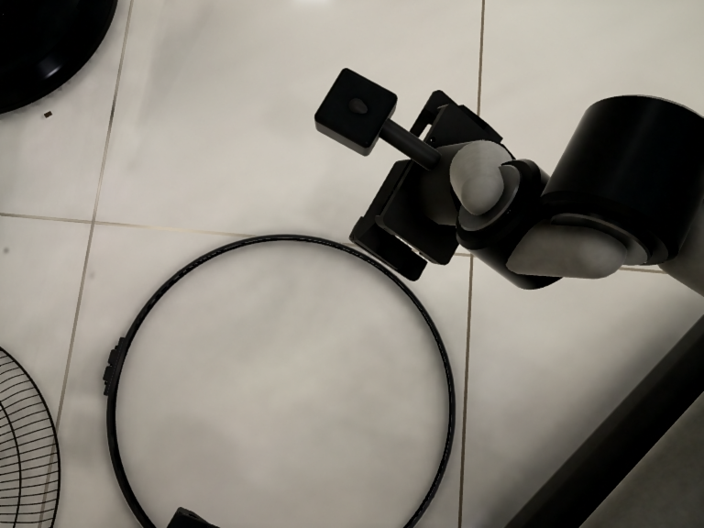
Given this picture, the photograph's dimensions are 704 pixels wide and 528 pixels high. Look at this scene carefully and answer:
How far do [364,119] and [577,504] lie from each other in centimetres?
32.7

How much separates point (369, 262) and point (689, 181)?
1.140 ft

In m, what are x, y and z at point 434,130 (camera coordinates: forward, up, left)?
(0.384, 0.094, -0.058)

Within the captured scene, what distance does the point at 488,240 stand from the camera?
0.910ft

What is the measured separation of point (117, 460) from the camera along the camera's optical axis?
20.09 inches

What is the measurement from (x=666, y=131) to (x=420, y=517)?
400 mm

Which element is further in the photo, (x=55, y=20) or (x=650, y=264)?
(x=55, y=20)

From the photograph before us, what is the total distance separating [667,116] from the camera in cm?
22.7

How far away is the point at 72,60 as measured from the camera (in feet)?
1.851

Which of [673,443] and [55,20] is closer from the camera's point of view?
[673,443]

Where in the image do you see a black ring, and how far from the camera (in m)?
[111,406], 0.516 m

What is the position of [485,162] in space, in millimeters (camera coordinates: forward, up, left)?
(297, 55, -73)

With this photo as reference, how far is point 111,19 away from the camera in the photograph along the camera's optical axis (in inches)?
23.07

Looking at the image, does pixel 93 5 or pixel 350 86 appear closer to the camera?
pixel 350 86

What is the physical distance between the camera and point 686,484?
34.5 cm

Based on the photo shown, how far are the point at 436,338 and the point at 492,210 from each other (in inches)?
10.90

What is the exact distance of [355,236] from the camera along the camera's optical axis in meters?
0.394

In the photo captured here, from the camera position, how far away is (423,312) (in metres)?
0.529
